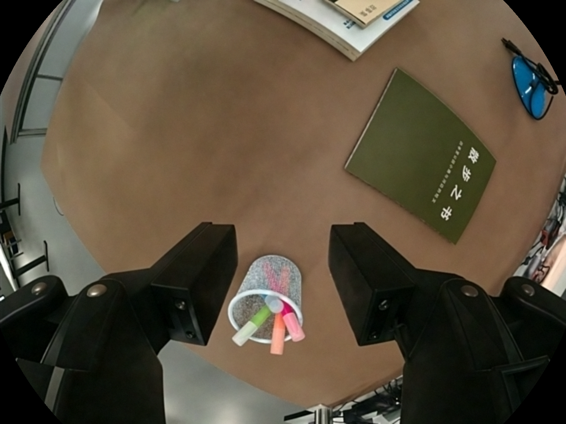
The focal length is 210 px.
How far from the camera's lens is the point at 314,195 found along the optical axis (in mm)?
283

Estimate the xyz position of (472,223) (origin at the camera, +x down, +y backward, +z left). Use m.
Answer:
(0.020, -0.266, -0.334)

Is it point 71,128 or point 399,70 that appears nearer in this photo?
point 399,70

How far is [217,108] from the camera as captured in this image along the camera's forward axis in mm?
263

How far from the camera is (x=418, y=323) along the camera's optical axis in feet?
0.121

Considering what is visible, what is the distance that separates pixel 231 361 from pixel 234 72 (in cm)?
57.3

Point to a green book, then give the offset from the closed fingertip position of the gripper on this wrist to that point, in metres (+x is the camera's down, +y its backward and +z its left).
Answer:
[421,151], offset (-0.097, -0.152, -0.192)

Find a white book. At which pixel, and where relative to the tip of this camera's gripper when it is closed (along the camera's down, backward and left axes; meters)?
(353, 33), offset (-0.239, -0.099, -0.090)

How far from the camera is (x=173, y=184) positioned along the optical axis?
298mm

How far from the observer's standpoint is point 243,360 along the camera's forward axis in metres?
0.391

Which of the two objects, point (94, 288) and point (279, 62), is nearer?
point (94, 288)

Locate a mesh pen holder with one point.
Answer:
(250, 274)

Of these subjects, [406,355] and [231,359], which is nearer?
[406,355]

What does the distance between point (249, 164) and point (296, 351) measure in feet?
1.212

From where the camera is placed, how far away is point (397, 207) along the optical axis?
27.5 cm

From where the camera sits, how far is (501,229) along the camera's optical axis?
259mm

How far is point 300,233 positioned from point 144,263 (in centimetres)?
31.1

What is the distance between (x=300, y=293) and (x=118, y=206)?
366 millimetres

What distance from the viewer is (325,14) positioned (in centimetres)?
18.3

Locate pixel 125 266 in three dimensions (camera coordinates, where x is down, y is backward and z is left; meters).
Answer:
(0.118, -0.357, 0.340)
